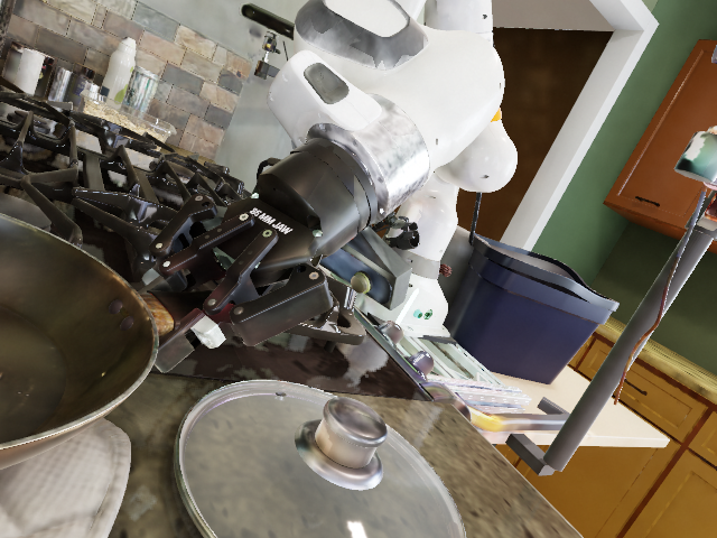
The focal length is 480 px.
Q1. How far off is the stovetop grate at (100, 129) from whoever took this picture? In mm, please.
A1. It's about 753 mm away.

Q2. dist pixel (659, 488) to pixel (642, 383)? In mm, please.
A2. Straight line: 352 mm.

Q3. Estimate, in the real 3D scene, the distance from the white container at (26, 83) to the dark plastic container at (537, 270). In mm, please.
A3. Looks like 1131 mm.

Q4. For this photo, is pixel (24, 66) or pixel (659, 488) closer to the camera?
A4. Pretty sure it's pixel (24, 66).

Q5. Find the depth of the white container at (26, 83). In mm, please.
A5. It's about 1022 mm away.

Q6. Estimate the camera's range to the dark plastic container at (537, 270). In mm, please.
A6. Estimated at 933 mm.

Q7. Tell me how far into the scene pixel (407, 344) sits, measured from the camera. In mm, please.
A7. Close to 860 mm.

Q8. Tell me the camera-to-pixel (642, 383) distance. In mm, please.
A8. Pixel (642, 383) sits about 1776 mm away.

